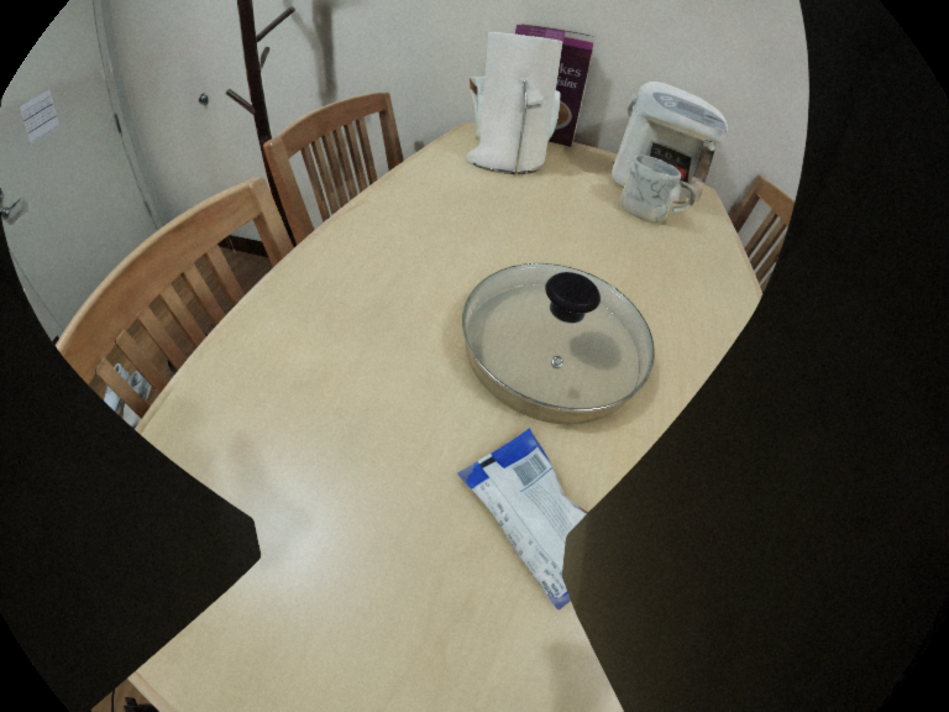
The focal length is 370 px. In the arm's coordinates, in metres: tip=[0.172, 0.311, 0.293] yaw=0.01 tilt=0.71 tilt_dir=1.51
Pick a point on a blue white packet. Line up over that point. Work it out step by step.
Blue white packet: at (544, 521)
Spot straight below the gripper: (434, 594)
Error right in the picture ≈ 0.080 m
Error up in the picture ≈ 0.054 m
Picture right, in the arm's axes = (cos(yaw), sin(yaw)) = (cos(0.01), sin(0.01)) = (1.000, 0.010)
Picture up, in the arm's axes = (-sin(yaw), cos(yaw)) = (-0.010, 1.000)
Move = error right * picture right + error up * picture up = 0.080 * (1.000, 0.010) + 0.054 * (-0.010, 1.000) = (0.079, 0.055) m
Target = tip + move = (0.172, 0.311) + (0.079, 0.055) = (0.251, 0.366) m
Distance to move = sqrt(0.079^2 + 0.055^2) = 0.096 m
Lined up to begin with (within 0.02 m)? 0.096 >= 0.02, so no
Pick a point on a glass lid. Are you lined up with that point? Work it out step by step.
Glass lid: at (544, 340)
Spot straight below the gripper: (434, 594)
Error right in the picture ≈ 0.090 m
Error up in the picture ≈ 0.210 m
Picture right, in the arm's axes = (cos(yaw), sin(yaw)) = (cos(0.01), sin(0.01)) = (1.000, 0.010)
Picture up, in the arm's axes = (-sin(yaw), cos(yaw)) = (-0.010, 1.000)
Move = error right * picture right + error up * picture up = 0.090 * (1.000, 0.010) + 0.210 * (-0.010, 1.000) = (0.088, 0.211) m
Target = tip + move = (0.172, 0.311) + (0.088, 0.211) = (0.260, 0.522) m
Distance to move = sqrt(0.088^2 + 0.211^2) = 0.229 m
Lined up (within 0.02 m)? 0.229 >= 0.02, so no
